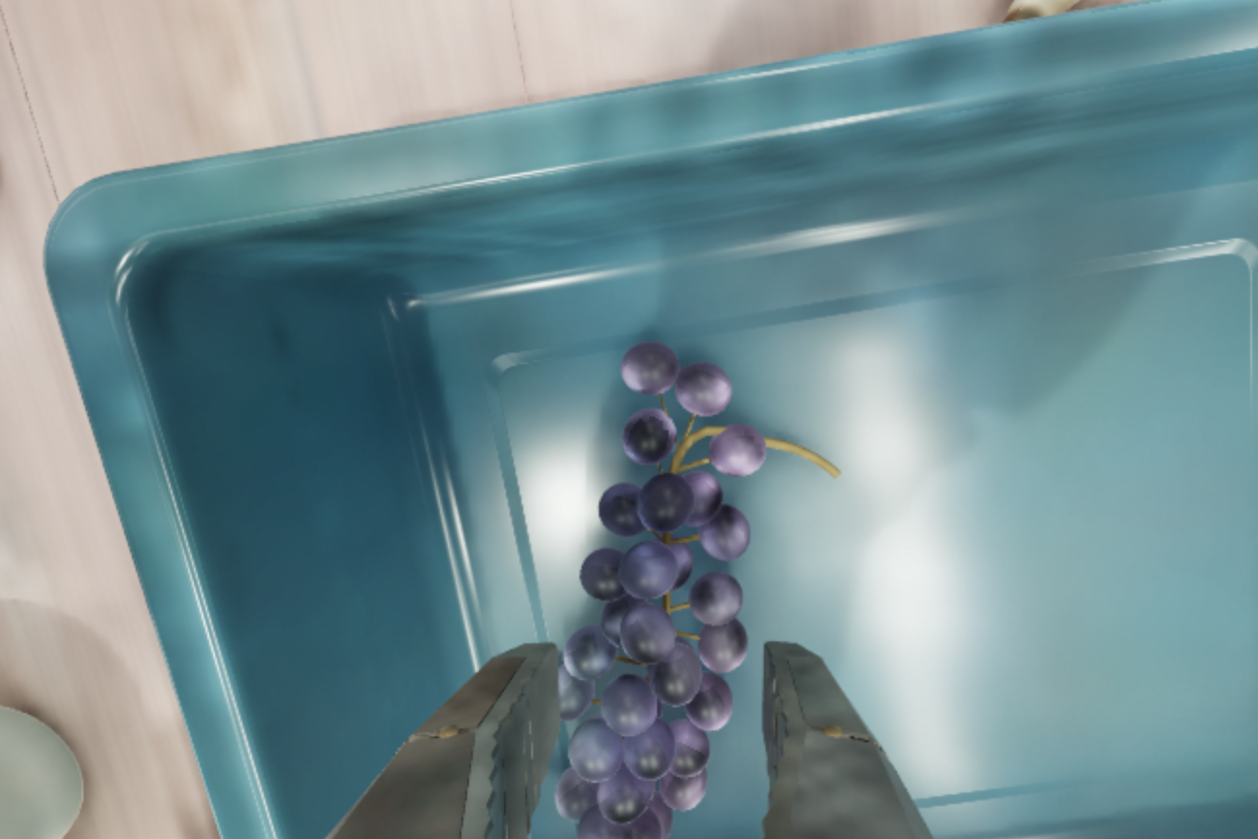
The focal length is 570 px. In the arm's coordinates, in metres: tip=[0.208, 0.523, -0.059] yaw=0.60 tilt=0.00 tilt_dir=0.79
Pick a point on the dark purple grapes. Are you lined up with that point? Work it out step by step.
Dark purple grapes: pixel (629, 752)
Going straight down, the gripper lands at: (661, 636)
Offset right in the image ≈ -0.010 m
Offset up in the image ≈ -0.038 m
Image right, in the arm's axes = (cos(yaw), sin(yaw)) = (cos(0.60), sin(0.60)) = (0.825, 0.565)
Image up, in the arm's axes = (-sin(yaw), cos(yaw)) = (-0.565, 0.825)
Move = offset right × image right + offset up × image up = -0.010 × (0.825, 0.565) + (-0.038) × (-0.565, 0.825) = (0.013, -0.037) m
Target = tip + move = (0.208, 0.523) + (0.013, -0.037) = (0.221, 0.486) m
Distance to move = √(0.013² + (-0.037)²) = 0.039 m
Lined up (within 0.02 m)? 0.039 ≥ 0.02, so no
